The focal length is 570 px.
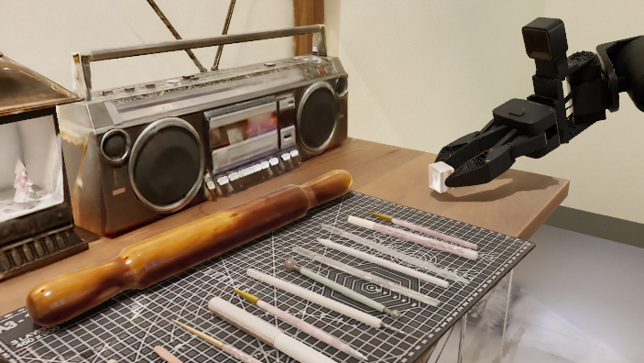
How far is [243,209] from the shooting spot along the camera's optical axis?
600 millimetres

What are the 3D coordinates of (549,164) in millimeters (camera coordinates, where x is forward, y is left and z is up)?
(2386, -957, 71)

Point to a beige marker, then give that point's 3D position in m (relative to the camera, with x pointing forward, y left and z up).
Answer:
(262, 326), at (0.447, 0.047, -0.114)

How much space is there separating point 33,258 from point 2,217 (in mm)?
50

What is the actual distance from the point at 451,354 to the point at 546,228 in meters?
1.035

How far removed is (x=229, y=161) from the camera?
74.7cm

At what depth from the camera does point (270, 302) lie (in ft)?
1.654

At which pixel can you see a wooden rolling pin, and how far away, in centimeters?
(149, 261), 51.0 centimeters

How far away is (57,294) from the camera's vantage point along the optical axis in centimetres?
45.4

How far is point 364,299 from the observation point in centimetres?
49.7

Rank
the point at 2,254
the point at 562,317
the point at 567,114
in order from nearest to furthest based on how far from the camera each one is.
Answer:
the point at 2,254 < the point at 562,317 < the point at 567,114

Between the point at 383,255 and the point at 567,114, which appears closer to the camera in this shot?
the point at 383,255

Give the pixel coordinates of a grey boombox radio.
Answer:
[234, 123]

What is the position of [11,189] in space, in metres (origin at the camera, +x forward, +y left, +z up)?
(0.605, 0.328, -0.008)

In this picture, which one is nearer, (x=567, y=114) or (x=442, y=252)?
(x=442, y=252)

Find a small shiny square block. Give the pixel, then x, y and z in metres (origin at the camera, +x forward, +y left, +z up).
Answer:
(435, 178), at (0.724, -0.145, 0.004)

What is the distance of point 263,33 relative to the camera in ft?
2.652

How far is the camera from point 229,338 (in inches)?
17.87

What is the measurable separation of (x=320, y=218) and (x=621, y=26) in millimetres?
1897

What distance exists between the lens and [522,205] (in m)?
0.720

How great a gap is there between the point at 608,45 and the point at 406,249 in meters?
0.471
